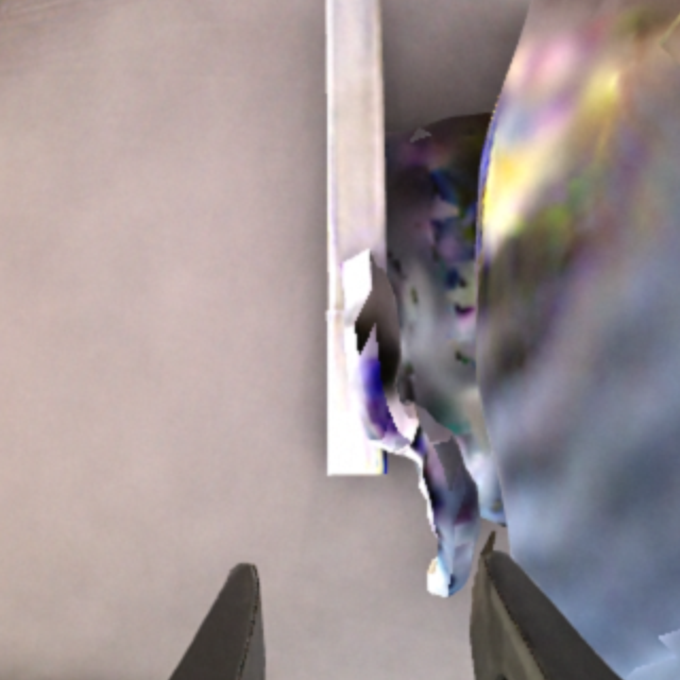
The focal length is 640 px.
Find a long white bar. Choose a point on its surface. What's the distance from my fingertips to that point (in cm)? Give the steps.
Where the fingertips would meet: at (369, 583), depth ~ 9.9 cm
Long white bar: at (360, 141), depth ~ 17.2 cm
Ahead = object depth - fingertip depth = 17.2 - 9.9 = 7.3 cm
Right of the fingertips ~ 0.3 cm
Down from the fingertips ~ -10.1 cm
Distance = sqrt(ahead**2 + right**2 + down**2) = sqrt(7.3**2 + 0.3**2 + (-10.1)**2) = 12.5 cm
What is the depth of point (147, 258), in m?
0.200
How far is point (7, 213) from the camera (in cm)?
20.1
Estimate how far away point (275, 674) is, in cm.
20.1
